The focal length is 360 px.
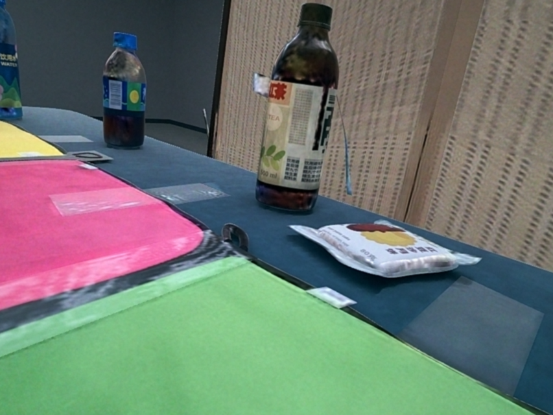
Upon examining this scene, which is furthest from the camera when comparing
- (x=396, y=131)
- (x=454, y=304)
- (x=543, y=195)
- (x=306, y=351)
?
(x=396, y=131)

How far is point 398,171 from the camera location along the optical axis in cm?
78.8

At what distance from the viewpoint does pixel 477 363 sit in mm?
181

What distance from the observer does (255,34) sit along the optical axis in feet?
4.258

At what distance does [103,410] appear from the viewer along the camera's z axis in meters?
0.122

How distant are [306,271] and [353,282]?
3.2cm

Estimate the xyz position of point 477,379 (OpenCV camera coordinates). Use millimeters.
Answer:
(93, 80, 169)

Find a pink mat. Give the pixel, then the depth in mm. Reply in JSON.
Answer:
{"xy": [19, 202], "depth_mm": 284}

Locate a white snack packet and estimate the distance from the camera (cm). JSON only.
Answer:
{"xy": [375, 248], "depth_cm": 25.3}

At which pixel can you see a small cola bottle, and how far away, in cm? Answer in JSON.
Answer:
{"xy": [118, 78], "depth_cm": 51.0}

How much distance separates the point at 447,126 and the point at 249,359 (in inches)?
26.53

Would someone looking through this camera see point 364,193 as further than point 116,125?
Yes

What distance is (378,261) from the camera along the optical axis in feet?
0.791

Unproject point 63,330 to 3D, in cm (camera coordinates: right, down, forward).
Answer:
(-9.1, 5.3, 15.5)

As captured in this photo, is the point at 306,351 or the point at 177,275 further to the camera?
the point at 177,275

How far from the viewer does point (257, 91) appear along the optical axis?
37.0 cm

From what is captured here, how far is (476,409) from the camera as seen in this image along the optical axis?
14.7 centimetres

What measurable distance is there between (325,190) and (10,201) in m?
0.823

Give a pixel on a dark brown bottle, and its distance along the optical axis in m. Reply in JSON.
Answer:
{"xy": [281, 165], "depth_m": 0.347}

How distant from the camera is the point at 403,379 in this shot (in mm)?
157

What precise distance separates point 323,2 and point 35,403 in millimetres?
1142
